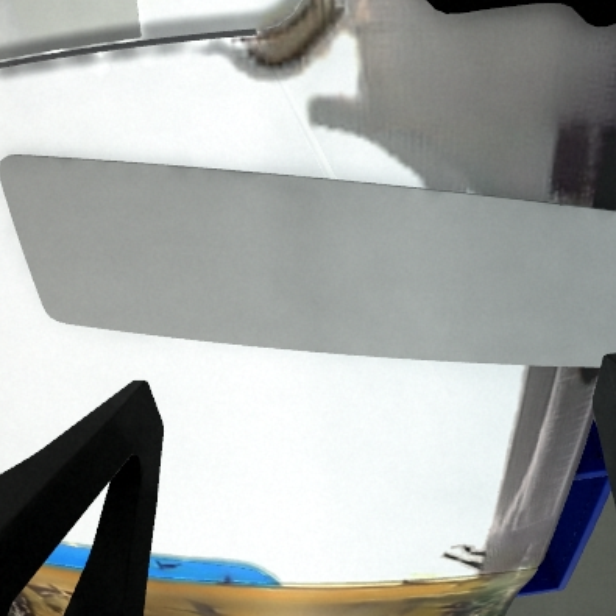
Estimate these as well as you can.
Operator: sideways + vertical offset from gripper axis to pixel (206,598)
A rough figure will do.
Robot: 12 centimeters left / 34 centimeters down
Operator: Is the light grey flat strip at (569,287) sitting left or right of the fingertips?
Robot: right
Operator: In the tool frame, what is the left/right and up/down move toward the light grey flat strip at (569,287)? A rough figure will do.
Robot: 8 centimeters right / 5 centimeters down
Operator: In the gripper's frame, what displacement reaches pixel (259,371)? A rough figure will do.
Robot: 4 centimeters left / 9 centimeters down / 11 centimeters forward
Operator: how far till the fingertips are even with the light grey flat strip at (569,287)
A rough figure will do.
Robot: 10 centimeters
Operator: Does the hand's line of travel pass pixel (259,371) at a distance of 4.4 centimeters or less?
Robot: no
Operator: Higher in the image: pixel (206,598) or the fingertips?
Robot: the fingertips
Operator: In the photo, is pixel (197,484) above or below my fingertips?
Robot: below
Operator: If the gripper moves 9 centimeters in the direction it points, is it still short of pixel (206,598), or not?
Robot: yes
